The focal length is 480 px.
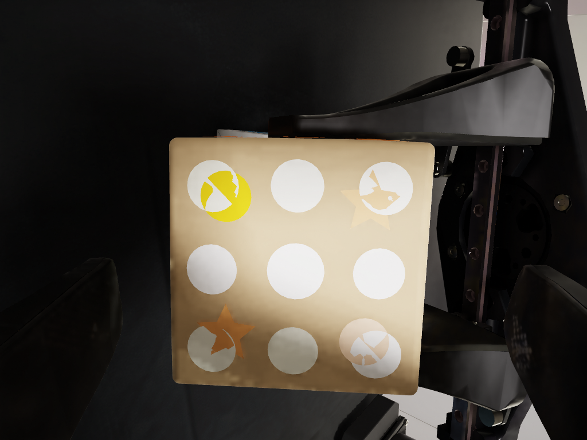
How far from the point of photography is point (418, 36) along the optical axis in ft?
1.737

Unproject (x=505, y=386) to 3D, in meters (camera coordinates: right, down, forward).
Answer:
(0.063, 0.050, 0.142)

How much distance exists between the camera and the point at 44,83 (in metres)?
0.243

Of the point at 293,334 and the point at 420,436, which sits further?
the point at 420,436

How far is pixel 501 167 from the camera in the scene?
0.159 metres

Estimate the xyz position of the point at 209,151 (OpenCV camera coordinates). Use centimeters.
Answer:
(-1.8, -1.4, 10.0)

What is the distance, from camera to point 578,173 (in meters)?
0.141

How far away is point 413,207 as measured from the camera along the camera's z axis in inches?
3.91

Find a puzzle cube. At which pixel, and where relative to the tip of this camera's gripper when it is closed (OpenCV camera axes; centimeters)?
[270,237], offset (-1.0, -1.4, -2.0)

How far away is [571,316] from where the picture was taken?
0.312 ft

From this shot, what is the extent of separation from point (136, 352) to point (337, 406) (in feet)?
0.999

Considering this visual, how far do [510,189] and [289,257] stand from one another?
0.101 metres

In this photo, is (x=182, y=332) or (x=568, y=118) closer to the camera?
(x=182, y=332)

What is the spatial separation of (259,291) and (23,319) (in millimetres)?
45

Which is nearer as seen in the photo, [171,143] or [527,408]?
[171,143]

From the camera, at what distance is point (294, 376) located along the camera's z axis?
4.18 inches

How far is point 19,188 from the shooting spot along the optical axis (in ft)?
0.799

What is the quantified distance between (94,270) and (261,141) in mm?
48
